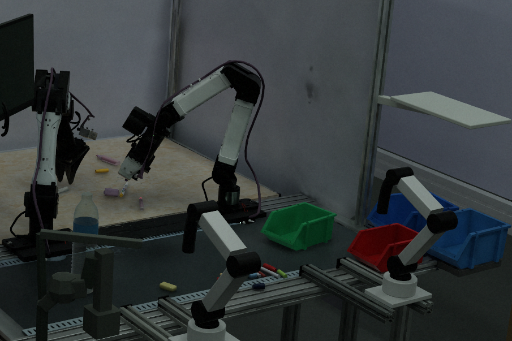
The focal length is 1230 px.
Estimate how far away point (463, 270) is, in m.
3.313
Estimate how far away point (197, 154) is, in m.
4.113
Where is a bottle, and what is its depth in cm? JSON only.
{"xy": [85, 221], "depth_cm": 292.7}
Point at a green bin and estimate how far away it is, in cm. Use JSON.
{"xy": [296, 234], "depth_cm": 334.0}
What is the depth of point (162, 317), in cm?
289.2
